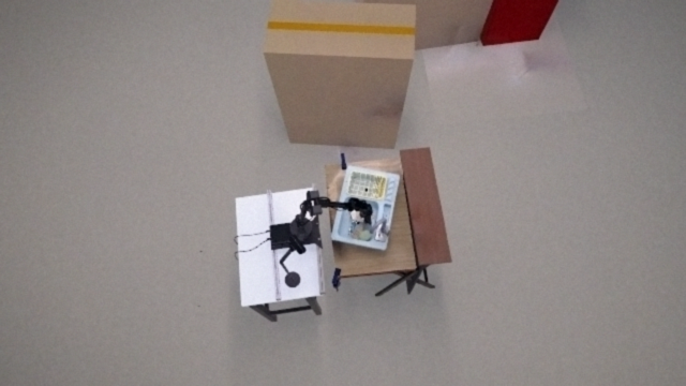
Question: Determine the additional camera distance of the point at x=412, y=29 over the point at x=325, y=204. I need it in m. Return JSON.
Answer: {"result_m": 0.49}

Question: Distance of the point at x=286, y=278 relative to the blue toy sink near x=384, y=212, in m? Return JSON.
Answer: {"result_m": 0.57}

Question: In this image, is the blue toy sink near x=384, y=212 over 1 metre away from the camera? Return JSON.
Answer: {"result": true}

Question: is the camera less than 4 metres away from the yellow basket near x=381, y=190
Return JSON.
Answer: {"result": true}

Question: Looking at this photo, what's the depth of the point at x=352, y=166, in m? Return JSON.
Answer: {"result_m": 2.35}

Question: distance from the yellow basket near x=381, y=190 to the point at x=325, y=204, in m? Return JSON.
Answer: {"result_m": 0.45}

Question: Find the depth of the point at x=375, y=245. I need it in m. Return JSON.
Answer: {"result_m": 2.19}

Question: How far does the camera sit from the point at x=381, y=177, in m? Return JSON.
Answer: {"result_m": 2.33}

